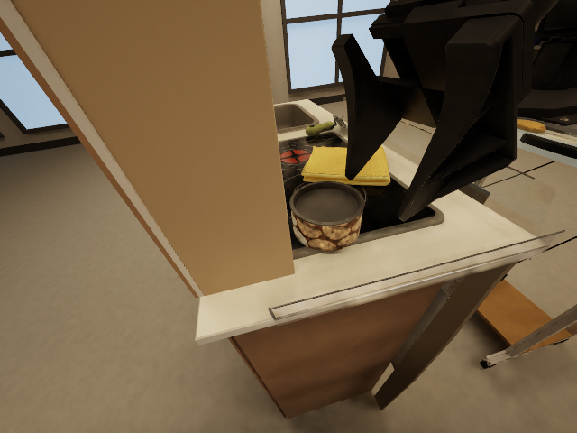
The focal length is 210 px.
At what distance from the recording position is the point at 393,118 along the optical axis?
21.1cm

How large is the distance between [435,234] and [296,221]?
5.03 inches

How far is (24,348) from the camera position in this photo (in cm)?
82.5

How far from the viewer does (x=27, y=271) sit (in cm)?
114.5

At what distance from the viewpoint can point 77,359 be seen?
2.547 feet

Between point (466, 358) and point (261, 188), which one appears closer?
point (261, 188)

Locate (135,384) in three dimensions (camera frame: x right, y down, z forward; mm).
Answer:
(-510, 562, 698)

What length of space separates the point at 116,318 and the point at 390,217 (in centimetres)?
115.4

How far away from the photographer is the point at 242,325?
0.144m

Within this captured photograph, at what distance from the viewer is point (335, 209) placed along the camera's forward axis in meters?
0.182

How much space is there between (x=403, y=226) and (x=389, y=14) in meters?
0.158

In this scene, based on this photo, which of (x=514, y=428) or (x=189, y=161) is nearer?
(x=189, y=161)

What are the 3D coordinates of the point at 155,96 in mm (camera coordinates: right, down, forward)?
(-52, -47, 81)

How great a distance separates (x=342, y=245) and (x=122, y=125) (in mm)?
159

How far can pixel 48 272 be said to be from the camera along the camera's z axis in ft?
3.690

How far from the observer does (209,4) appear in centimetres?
6.9

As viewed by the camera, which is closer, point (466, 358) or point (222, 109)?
point (222, 109)
